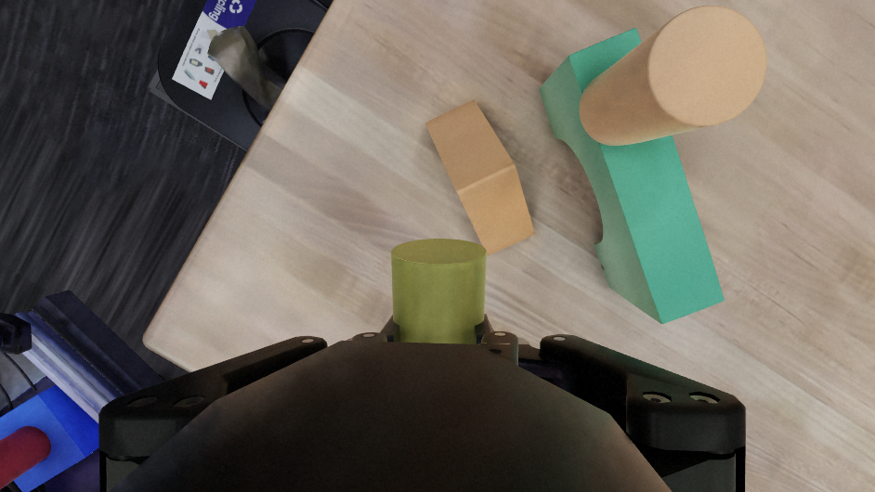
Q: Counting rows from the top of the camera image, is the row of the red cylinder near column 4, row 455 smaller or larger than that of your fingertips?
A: Larger.
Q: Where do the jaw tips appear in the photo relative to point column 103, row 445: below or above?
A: Above.
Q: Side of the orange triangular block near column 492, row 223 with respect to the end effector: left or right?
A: Right.
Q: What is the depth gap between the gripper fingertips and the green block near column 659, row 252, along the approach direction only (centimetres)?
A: Roughly 3.5 cm.
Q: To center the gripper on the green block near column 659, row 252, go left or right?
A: Right.
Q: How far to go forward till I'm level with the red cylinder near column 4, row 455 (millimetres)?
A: Roughly 169 mm.
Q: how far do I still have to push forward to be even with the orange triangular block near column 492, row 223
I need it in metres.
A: Roughly 0.084 m.
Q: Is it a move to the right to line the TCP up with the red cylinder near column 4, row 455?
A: No.
